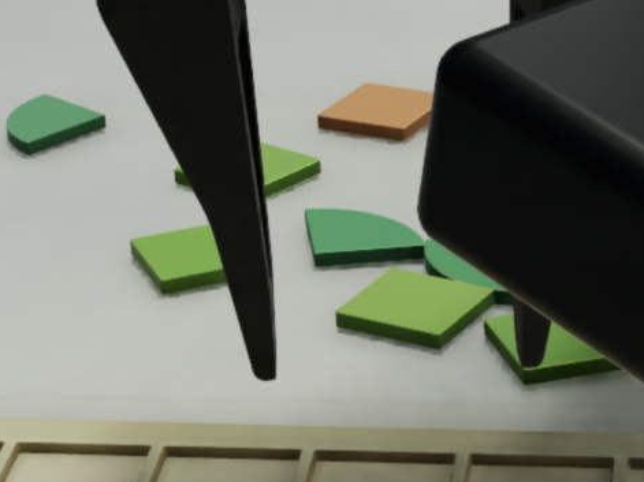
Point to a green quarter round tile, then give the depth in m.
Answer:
(41, 112), 0.674 m

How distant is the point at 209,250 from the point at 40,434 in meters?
0.098

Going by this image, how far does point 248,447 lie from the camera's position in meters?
0.490

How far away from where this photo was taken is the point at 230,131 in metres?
0.404

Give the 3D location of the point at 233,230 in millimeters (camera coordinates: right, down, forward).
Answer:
(-14, -2, 415)

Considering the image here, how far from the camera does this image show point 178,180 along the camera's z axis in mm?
633

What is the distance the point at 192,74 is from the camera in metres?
0.398

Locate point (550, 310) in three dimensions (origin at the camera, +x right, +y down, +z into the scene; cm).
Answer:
(2.2, 0.7, 24.5)

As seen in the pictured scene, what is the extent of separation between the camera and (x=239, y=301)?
42.3 cm

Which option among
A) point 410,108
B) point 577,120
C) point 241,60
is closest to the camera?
point 577,120

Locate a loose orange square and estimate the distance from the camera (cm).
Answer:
[413, 109], 66.2 cm

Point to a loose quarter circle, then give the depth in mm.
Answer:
(369,232), 590 mm

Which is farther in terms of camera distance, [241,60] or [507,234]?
[241,60]

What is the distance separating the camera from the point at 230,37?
15.52 inches

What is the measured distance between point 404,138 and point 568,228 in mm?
413

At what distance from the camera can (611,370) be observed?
20.77 inches

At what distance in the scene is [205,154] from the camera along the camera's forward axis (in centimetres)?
40.6

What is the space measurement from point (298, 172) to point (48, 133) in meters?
0.073

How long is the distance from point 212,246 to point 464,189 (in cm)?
34.2

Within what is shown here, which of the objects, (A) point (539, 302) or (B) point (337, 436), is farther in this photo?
(B) point (337, 436)
